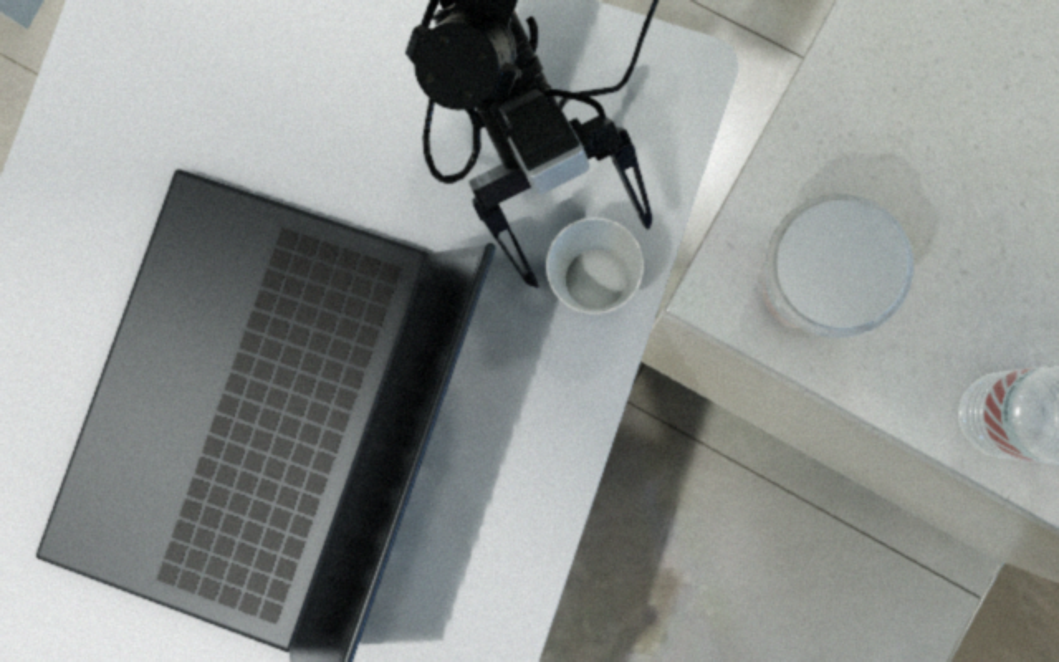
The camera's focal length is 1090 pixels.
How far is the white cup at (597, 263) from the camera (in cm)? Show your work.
True size ≈ 7.6 cm
Opposite edges: (551, 287), (638, 244)
Apparent size = sqrt((638 - 551)^2 + (287 - 244)^2) = 97 px
Distance = focal length * true size / apparent size = 1090 * 7.6 / 97 = 85.4 cm
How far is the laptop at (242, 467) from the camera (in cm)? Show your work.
True size ≈ 35.8 cm
Opposite edges: (191, 617), (329, 219)
Apparent size = sqrt((329 - 191)^2 + (617 - 219)^2) = 421 px
Distance = focal length * true size / apparent size = 1090 * 35.8 / 421 = 92.7 cm
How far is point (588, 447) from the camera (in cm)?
93.6
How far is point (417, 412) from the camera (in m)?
0.74
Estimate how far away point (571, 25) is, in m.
0.96
